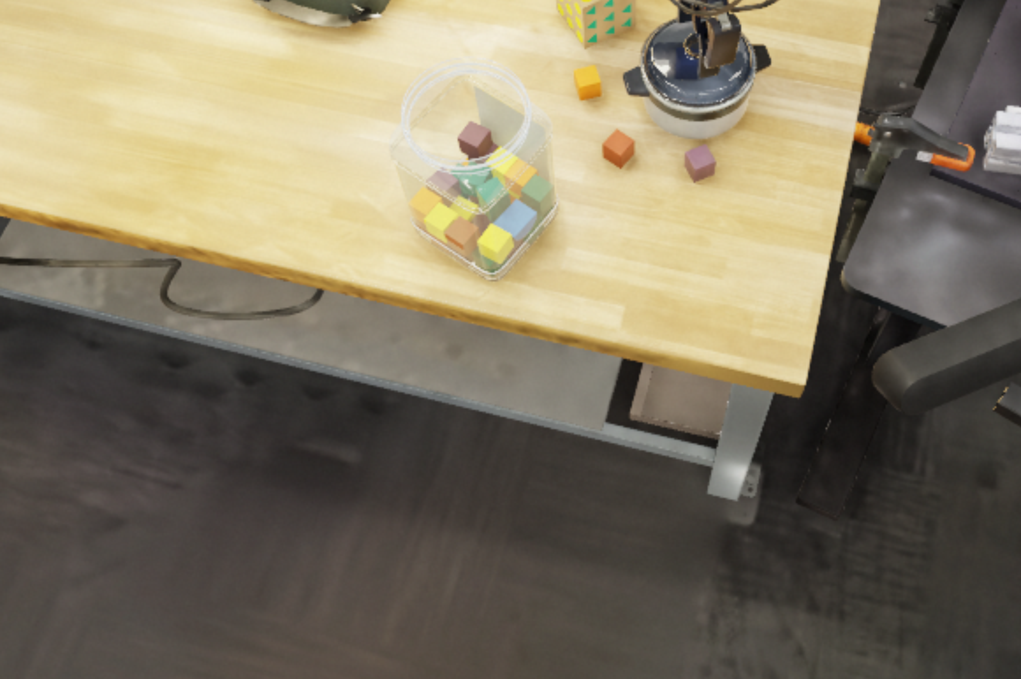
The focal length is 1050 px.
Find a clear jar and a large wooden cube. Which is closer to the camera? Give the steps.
Clear jar: at (456, 190), depth ~ 95.9 cm
Large wooden cube: at (594, 29), depth ~ 120.2 cm
Depths: 95.9 < 120.2
Closer: clear jar
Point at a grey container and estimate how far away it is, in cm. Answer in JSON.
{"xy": [634, 80], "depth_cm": 113.7}
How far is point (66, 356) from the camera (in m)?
1.893
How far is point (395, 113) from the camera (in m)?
1.193
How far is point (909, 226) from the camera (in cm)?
106.9
